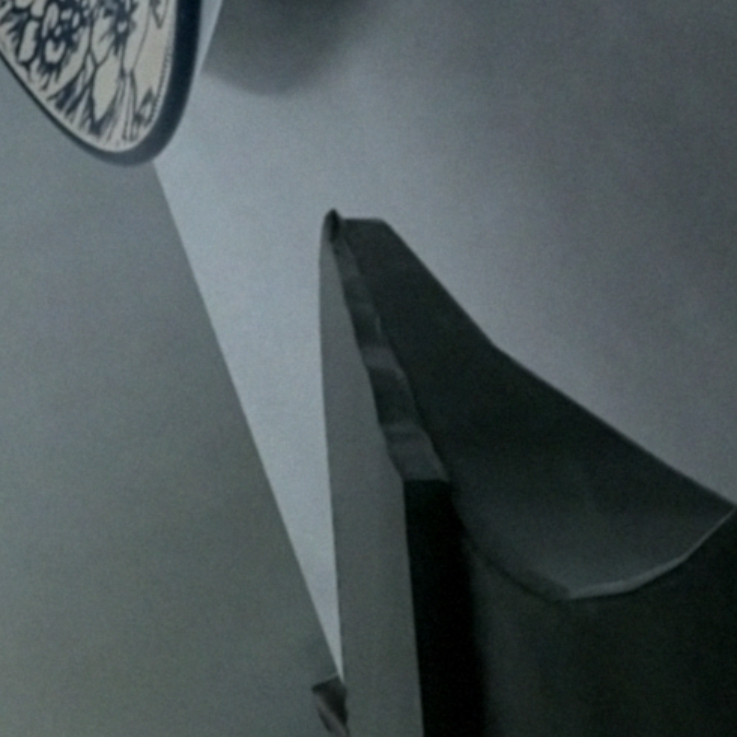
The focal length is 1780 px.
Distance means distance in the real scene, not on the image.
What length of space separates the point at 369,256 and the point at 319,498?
210 millimetres

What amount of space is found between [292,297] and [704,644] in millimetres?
256

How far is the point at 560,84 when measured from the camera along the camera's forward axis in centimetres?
17.4

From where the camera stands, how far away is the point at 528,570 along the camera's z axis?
7.2 cm

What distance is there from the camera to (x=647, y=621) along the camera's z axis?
5.1cm

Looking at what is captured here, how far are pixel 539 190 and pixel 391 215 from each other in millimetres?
49

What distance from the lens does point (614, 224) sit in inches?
6.96

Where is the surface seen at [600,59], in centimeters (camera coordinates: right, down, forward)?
(2.2, -2.9, 16.4)

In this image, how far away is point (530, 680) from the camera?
7.0cm

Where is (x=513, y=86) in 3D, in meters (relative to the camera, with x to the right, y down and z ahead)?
(0.015, -0.029, 0.184)

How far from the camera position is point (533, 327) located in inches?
8.18

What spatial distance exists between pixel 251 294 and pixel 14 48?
67mm

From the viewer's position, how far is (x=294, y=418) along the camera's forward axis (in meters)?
0.336

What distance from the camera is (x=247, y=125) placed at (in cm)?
28.1

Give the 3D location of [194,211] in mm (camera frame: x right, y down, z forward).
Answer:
(-33, -30, 339)

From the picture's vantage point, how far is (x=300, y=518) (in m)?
0.368
